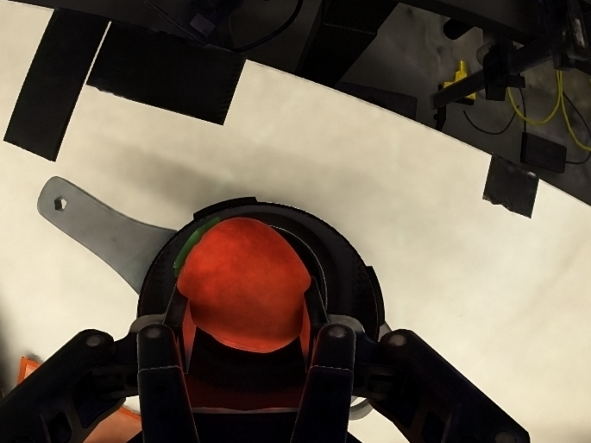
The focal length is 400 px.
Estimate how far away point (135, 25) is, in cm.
25.8
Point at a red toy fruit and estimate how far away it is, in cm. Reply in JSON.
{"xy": [239, 307], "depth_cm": 13.7}
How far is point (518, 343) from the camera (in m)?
0.256
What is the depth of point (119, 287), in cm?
26.0
